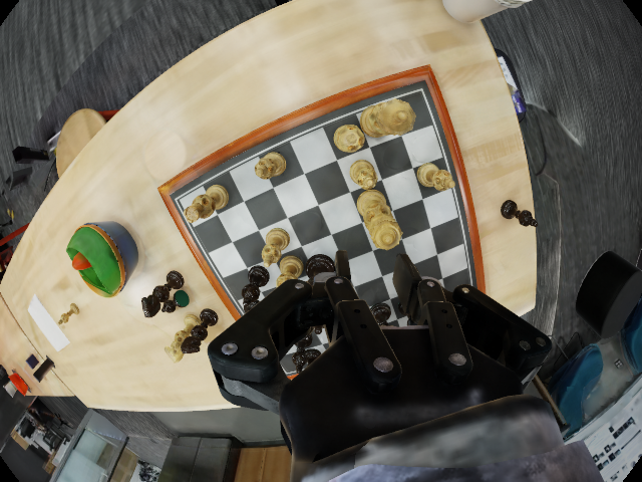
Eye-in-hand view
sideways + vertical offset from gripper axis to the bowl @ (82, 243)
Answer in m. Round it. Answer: 0.38 meters left and 0.03 meters down
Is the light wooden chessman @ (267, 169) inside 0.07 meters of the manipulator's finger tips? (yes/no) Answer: no
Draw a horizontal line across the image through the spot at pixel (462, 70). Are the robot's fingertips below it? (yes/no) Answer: yes
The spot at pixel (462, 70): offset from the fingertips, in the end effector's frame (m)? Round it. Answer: 0.14 meters right, 0.18 meters up and 0.17 meters forward
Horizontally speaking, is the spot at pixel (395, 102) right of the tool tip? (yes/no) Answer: yes
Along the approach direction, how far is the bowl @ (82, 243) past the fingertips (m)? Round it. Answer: about 0.09 meters
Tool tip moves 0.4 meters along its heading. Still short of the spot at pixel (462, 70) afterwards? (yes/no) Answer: no
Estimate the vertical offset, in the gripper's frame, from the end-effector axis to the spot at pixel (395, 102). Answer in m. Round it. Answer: 0.11 meters up
